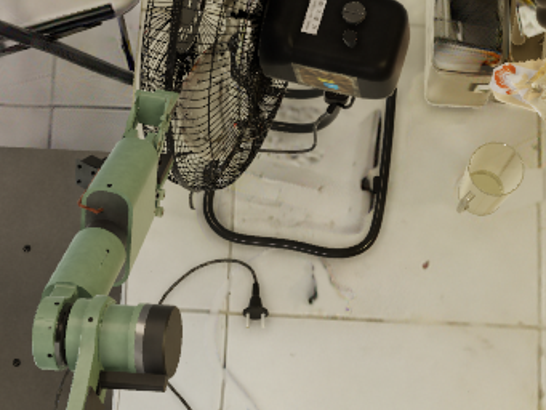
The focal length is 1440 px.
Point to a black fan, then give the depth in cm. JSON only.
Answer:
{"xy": [369, 52], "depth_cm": 153.7}

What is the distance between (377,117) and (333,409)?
38.5cm

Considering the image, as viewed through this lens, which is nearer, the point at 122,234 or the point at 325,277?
the point at 122,234

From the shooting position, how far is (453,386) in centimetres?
179.8

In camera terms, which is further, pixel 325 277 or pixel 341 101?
pixel 325 277

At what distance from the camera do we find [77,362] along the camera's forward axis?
1.064 metres

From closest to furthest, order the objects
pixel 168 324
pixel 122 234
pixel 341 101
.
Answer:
pixel 168 324 < pixel 122 234 < pixel 341 101

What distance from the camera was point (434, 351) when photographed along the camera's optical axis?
1.809 m

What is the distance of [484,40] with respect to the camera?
172.0cm

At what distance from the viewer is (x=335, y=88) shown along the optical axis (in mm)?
1600

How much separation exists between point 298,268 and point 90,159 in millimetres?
578

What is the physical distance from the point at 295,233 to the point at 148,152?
23.83 inches

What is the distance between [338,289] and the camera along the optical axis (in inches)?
71.88

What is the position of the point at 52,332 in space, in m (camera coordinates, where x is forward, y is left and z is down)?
(1.077, 0.165, 0.095)

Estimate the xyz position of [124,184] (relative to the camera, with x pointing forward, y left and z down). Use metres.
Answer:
(1.203, 0.124, -0.017)

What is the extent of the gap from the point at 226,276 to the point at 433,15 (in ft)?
1.369

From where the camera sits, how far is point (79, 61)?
2495 millimetres

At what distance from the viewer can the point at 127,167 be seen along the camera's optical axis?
1226mm

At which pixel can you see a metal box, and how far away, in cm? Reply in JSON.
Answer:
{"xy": [471, 52], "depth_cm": 171.7}
